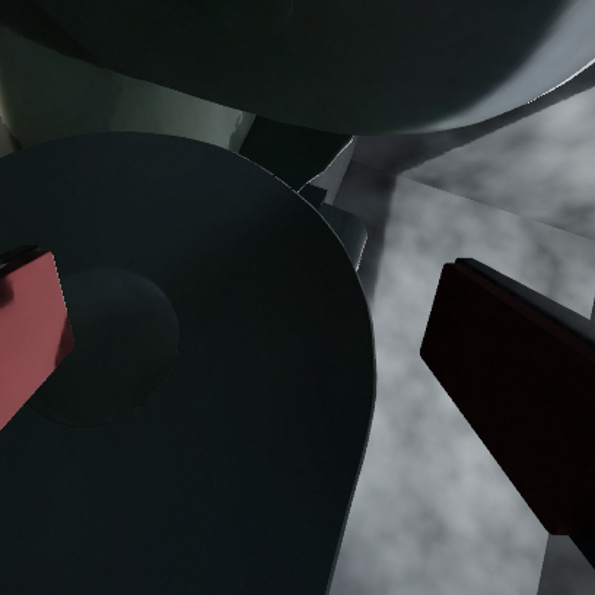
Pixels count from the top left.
Straight-line distance, gripper fingertips to the surface at x=274, y=31 (meters)? Answer: Roughly 0.072 meters.
